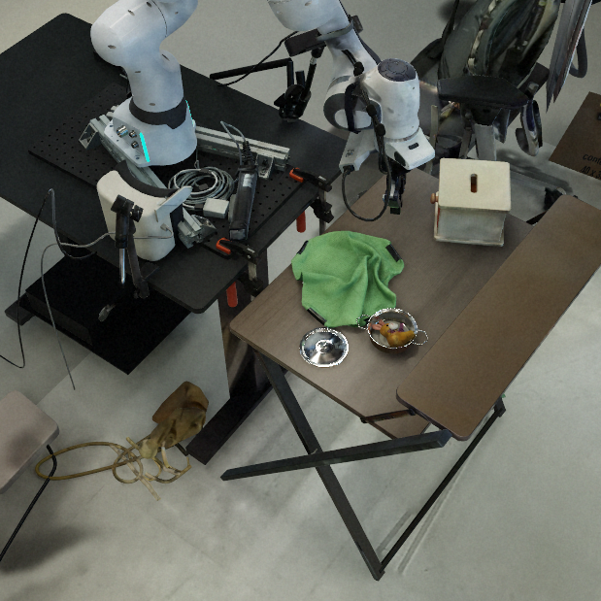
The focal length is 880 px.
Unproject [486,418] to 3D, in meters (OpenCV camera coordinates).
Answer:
(0.521, 0.331, 2.480)

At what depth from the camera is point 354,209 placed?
6.556ft

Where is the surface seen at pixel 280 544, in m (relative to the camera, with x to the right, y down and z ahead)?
(-0.052, 0.619, 2.243)

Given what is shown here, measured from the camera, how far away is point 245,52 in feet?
11.660

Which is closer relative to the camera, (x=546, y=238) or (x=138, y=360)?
(x=546, y=238)

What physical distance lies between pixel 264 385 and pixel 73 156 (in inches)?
33.21

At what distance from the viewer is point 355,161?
1.713 metres

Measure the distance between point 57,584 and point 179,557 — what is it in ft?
0.998

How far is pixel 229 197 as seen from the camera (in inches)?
77.26

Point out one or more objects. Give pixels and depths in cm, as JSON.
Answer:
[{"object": "silver pot lid", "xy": [324, 347], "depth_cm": 174.3}, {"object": "wooden box", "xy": [488, 214], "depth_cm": 186.0}, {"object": "silver metal pot", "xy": [376, 335], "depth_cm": 177.6}, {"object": "orange plush toy", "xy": [399, 334], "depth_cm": 173.5}, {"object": "green rucksack", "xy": [506, 17], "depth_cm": 235.8}, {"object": "green cloth", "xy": [329, 269], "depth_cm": 188.3}]

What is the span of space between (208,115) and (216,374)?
2.583ft

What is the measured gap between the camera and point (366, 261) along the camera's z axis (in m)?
1.865

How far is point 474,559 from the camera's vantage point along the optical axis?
2.223m

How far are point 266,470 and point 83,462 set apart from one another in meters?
0.593

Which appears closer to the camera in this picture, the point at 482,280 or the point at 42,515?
the point at 482,280

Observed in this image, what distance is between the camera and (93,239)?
1.904 m

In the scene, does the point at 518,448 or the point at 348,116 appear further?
the point at 518,448

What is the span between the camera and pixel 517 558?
2226mm
